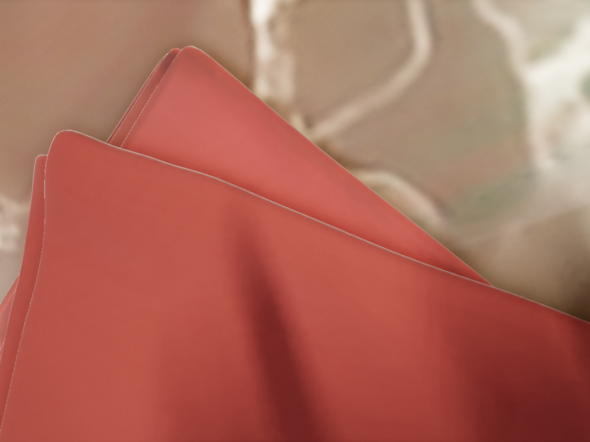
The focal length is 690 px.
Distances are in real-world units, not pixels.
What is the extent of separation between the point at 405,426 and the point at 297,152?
73 mm

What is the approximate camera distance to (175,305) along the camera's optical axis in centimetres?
19.1

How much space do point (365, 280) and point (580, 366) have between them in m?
0.049

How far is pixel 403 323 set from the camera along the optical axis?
0.159 m

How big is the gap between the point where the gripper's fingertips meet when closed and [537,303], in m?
0.099

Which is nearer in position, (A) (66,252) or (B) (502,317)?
(B) (502,317)

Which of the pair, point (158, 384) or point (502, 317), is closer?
point (502, 317)

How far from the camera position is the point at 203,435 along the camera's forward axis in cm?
18.8

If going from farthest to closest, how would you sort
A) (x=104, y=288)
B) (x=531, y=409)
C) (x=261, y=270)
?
(x=104, y=288) > (x=261, y=270) > (x=531, y=409)

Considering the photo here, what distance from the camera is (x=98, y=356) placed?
0.669ft

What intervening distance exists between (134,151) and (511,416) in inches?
4.94

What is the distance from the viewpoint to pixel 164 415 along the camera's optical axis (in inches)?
7.61

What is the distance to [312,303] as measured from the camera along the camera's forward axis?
0.171 metres

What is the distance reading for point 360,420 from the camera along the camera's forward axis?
0.168 meters

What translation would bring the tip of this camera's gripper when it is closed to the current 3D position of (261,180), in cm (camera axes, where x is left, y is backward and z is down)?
(0.8, -11.5, -0.6)

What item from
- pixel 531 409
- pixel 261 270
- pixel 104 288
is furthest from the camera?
pixel 104 288

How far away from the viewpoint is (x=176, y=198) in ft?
0.610

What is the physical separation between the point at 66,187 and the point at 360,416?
0.106 meters

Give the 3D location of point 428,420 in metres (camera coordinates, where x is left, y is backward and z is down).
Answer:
(-0.031, -0.160, 0.046)

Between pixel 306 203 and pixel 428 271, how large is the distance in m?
0.038

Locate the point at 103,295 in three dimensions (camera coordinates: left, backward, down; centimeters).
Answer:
(5.7, -20.3, 2.2)

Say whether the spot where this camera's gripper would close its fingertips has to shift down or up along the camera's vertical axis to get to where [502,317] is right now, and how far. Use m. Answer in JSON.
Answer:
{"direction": "down", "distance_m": 0.026}

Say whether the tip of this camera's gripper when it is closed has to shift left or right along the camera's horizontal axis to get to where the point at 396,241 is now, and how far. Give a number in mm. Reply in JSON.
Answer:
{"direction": "right", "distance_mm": 25}

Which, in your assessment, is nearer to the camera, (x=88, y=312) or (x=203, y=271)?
(x=203, y=271)

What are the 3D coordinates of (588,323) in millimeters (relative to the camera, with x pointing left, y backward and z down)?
(-62, -147, 22)

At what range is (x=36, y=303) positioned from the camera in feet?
0.705
